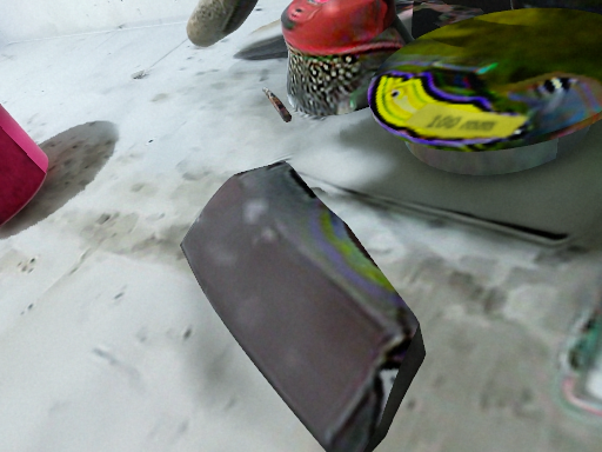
Input: For the brown sanding block @ (336,297) and the yellow disc @ (519,75), whose distance to the camera is larger?
Output: the yellow disc
Input: The surface at (393,410) and the surface at (517,52): which is further from the camera?
Output: the surface at (517,52)
Input: Along the viewing direction, how far away is the surface at (314,26)? Use metres.
Output: roughly 0.195 meters
